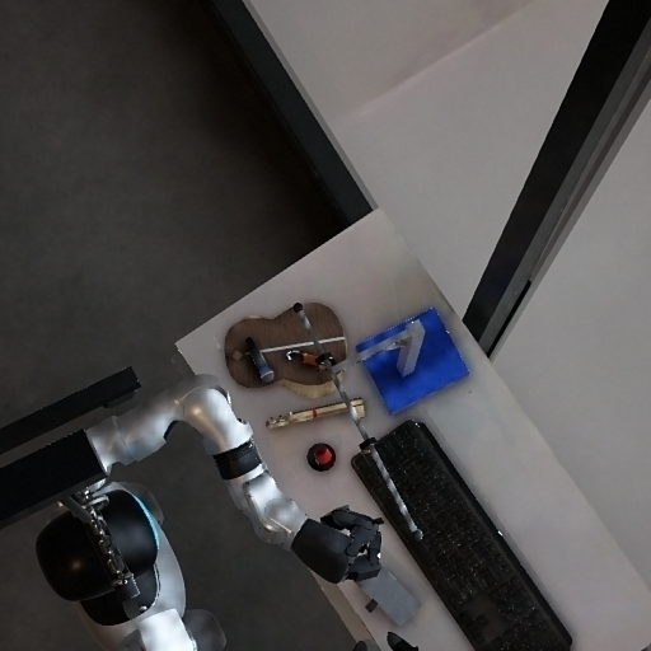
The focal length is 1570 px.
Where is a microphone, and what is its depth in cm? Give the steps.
Location: (268, 374)
Endpoints: (248, 337), (270, 381)
Size in the image = √((270 − 248)² + (381 − 337)²) = 49 px
Actual size ≈ 8.0 cm
Distance from the camera = focal length × actual size / size in the image = 1570 × 8.0 / 49 = 256.3 cm
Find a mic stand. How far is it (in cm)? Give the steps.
Location: (319, 455)
Endpoints: (306, 457), (335, 457)
Size in the image = 335 − 306 = 29 px
Actual size ≈ 4.4 cm
Distance from the camera = focal length × actual size / size in the image = 1570 × 4.4 / 29 = 238.2 cm
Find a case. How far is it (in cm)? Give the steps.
Location: (375, 589)
Endpoints: (370, 612), (399, 583)
Size in the image = √((399 − 370)² + (612 − 583)²) = 41 px
Actual size ≈ 6.1 cm
Distance from the camera = focal length × actual size / size in the image = 1570 × 6.1 / 41 = 233.6 cm
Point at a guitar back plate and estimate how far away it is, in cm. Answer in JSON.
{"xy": [268, 341], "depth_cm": 248.0}
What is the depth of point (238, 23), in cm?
326.0
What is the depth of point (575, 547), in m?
2.415
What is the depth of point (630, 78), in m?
1.593
